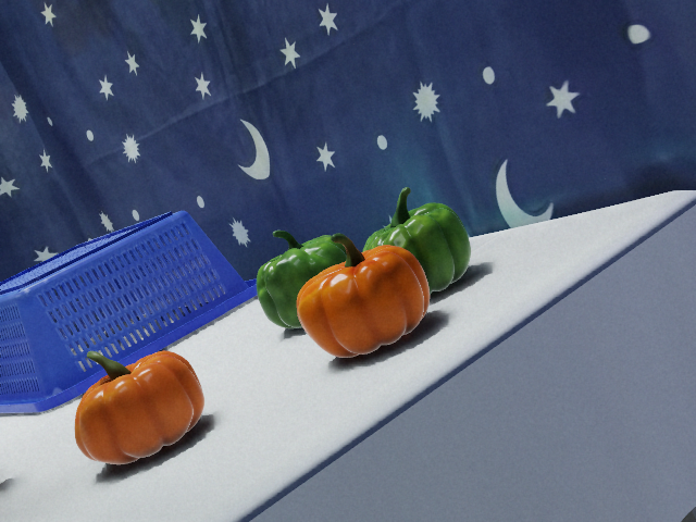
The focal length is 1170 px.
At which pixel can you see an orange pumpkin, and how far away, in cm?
(147, 392), 70.0 cm

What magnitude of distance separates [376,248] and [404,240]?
0.051 metres

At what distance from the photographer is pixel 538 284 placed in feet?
2.323

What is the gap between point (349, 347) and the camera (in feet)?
2.340

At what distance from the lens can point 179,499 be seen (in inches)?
23.65

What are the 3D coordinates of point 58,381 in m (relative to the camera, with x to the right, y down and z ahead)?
(-0.260, 0.108, 1.052)

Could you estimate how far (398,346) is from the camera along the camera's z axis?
28.02 inches

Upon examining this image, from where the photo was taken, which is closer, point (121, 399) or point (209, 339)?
point (121, 399)

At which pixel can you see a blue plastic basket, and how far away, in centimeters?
[45,359], 105.4 centimeters

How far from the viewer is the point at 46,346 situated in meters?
1.055

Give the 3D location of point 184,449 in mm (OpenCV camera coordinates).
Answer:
(-97, 112, 697)

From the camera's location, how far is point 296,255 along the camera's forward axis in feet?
2.882

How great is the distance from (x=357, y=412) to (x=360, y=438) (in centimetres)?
2.6

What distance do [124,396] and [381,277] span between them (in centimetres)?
16.8

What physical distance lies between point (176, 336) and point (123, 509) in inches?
18.53

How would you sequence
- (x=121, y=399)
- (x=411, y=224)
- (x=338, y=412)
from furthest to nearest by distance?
(x=411, y=224), (x=121, y=399), (x=338, y=412)

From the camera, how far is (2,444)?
0.983m

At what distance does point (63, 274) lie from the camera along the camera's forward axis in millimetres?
1080

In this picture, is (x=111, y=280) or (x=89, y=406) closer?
(x=89, y=406)
